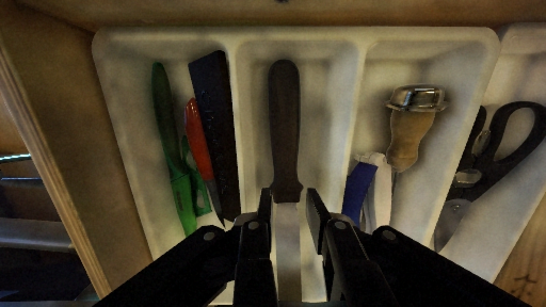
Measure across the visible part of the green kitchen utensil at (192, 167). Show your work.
Actual size ~ 9.9 cm
Opposite edges: (184, 135), (204, 215)
Size in the image = sqrt((204 - 184)**2 + (215 - 135)**2) = 82 px
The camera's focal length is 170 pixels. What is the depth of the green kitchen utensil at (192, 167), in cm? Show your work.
Depth = focal length * actual size / size in the image = 170 * 9.9 / 82 = 20.5 cm
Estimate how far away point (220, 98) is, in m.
0.148
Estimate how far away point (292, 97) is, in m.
0.150
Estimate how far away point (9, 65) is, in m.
0.083
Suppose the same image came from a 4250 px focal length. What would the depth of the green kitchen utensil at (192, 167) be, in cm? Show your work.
Depth = focal length * actual size / size in the image = 4250 * 9.9 / 82 = 513.1 cm
